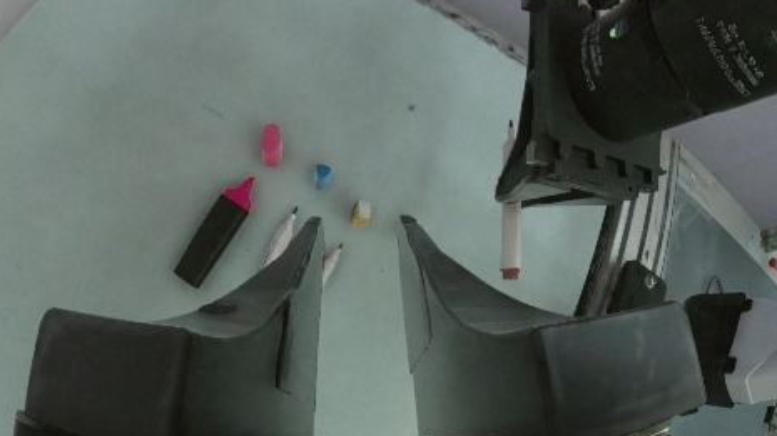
How far are the fingers' ends from the white pen at x=508, y=271? A rough figure will do.
13 cm
From the fingertips, how far forward (along the gripper axis) is the black highlighter at x=221, y=211? A rough figure will do.
8 cm
How much does the wrist need to advance for the fingertips to be even with the spot at pixel x=208, y=243? A rough figure will do.
6 cm
Test item: indicate whether the black highlighter at x=221, y=211 is located left or right of the gripper.
left
